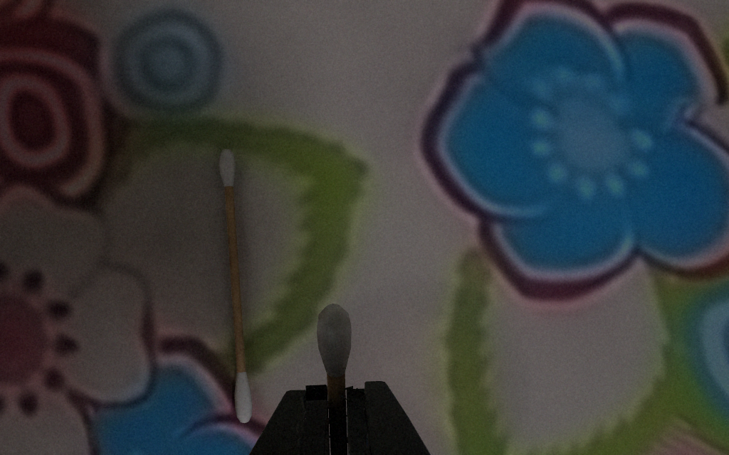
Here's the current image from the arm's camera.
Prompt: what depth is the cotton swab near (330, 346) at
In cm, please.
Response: 8.8

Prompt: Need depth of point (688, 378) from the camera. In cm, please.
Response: 18.3

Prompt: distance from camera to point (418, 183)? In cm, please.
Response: 19.0

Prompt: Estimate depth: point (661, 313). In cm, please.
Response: 18.5

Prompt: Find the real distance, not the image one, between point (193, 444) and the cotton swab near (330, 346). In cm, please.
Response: 10.9

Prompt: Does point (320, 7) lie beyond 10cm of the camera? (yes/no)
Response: yes

